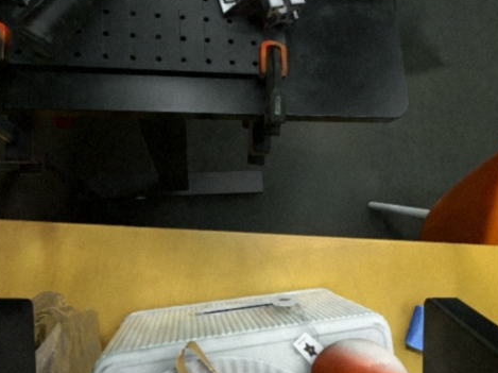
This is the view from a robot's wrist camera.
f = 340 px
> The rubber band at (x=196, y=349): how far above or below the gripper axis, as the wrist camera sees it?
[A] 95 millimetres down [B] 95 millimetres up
[A]
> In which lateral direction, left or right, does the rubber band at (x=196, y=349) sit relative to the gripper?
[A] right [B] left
[B]
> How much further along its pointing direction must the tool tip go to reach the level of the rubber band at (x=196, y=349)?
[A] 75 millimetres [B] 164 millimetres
[B]
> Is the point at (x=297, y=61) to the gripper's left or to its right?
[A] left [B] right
[B]
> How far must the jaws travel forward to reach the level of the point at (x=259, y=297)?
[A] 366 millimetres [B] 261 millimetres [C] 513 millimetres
[A]
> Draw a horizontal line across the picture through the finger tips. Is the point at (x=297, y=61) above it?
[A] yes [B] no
[A]
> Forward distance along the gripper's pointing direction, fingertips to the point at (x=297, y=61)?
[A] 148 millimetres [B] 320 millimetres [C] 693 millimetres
[B]
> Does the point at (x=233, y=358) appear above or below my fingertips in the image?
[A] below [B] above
[A]
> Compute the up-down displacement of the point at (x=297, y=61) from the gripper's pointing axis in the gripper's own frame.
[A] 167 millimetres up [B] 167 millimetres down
[A]
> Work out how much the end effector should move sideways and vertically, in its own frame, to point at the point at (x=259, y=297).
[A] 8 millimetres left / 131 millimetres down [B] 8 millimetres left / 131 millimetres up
[A]
